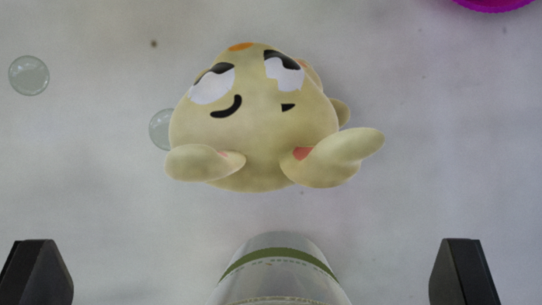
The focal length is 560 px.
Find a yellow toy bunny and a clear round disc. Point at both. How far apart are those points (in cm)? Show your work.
Yellow toy bunny: pixel (262, 111), depth ≈ 17.4 cm
Clear round disc: pixel (35, 72), depth ≈ 26.2 cm
Offset across the image ≈ 11.3 cm
Depth offset = 26.2 - 17.4 = 8.8 cm
Straight-line distance = √(offset across the image² + depth offset²) = √(11.3² + 8.8²) = 14.3 cm
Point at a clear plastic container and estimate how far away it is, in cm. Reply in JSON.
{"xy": [299, 273], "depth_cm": 22.0}
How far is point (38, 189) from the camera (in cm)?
28.3
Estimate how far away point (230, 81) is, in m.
0.179
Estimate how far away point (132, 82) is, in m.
0.270
